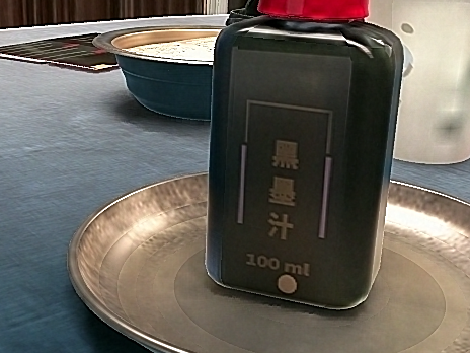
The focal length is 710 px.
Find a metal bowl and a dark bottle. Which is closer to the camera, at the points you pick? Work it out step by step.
Metal bowl: at (169, 84), depth ≈ 37.1 cm
Dark bottle: at (292, 93), depth ≈ 17.9 cm
Depths: 17.9 < 37.1
Answer: dark bottle
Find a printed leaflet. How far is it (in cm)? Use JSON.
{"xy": [93, 56], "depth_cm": 54.8}
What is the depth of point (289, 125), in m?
0.182
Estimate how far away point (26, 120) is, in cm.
37.6
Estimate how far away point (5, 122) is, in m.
0.370
